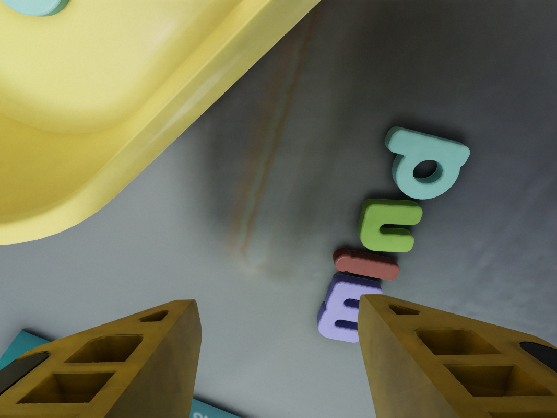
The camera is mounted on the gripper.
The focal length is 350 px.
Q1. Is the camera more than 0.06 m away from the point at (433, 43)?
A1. yes

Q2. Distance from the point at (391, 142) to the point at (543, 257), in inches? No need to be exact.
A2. 4 in

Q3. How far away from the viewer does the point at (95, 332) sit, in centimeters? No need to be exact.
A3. 7 cm

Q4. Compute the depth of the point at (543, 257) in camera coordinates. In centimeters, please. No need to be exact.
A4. 17 cm

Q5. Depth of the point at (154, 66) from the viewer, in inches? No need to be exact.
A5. 5 in

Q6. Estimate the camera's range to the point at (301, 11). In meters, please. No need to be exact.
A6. 0.06 m

